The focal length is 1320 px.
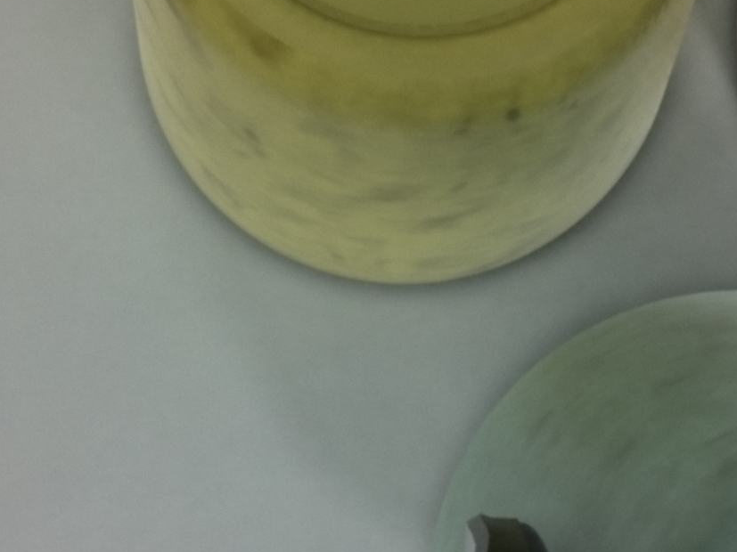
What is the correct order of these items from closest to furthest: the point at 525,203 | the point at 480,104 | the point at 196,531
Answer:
1. the point at 480,104
2. the point at 525,203
3. the point at 196,531

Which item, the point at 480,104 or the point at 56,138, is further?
the point at 56,138

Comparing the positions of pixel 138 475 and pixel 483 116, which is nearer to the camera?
pixel 483 116

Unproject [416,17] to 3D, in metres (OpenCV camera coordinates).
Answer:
(0.004, -0.023, 0.118)

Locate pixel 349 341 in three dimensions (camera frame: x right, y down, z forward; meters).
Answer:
(-0.003, 0.010, 0.200)

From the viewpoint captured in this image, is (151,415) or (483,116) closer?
(483,116)

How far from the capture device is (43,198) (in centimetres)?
20.2

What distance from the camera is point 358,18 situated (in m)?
0.118

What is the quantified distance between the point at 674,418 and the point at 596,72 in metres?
0.033

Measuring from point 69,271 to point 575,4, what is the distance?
108 mm

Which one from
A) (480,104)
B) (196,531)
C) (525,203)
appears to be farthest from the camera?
(196,531)

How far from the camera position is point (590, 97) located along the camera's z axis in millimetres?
129

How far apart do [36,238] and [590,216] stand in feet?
0.277

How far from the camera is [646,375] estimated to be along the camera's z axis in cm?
13.2

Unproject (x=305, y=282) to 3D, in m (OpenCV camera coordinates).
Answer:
(-0.010, 0.001, 0.201)

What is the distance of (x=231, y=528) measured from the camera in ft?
0.654

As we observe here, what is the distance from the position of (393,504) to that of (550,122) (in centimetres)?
8.6

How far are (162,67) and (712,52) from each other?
8.9 centimetres

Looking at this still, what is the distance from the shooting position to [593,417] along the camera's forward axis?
13.1cm

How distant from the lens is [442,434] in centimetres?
20.0

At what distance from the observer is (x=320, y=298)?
0.201m

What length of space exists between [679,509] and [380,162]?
0.053 metres

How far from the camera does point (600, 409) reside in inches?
5.19
